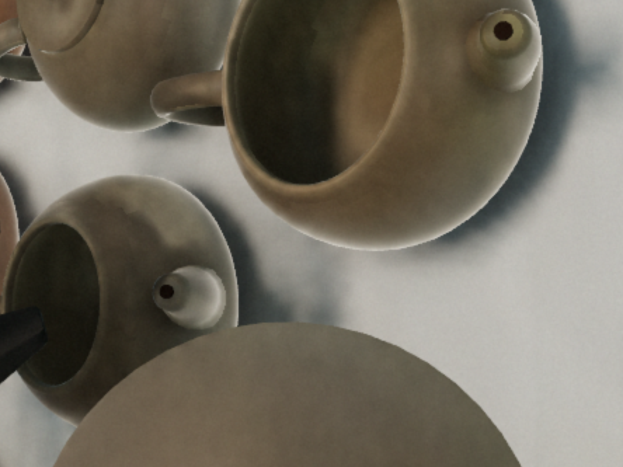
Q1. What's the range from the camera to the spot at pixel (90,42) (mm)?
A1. 294 millimetres.

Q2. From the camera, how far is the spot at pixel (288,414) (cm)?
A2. 11.6 centimetres.

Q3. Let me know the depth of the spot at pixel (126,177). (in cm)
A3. 30.4 centimetres.

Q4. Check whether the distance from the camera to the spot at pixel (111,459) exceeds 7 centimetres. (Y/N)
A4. Y.

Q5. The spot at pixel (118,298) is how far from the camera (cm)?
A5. 27.6 centimetres.

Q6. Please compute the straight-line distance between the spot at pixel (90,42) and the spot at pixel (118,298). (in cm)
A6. 7.3 centimetres.

